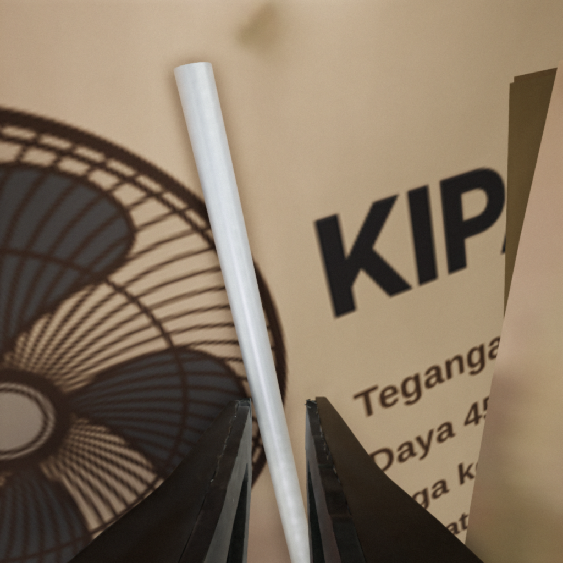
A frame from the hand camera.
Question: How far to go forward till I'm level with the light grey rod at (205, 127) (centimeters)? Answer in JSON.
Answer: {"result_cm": 1.0}

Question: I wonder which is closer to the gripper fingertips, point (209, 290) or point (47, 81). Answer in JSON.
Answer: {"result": "point (209, 290)"}

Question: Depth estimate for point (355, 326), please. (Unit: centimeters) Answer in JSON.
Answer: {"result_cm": 11.0}

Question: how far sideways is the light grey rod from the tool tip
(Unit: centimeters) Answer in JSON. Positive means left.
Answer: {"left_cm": 1.4}

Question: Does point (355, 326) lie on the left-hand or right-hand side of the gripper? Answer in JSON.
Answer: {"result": "right"}

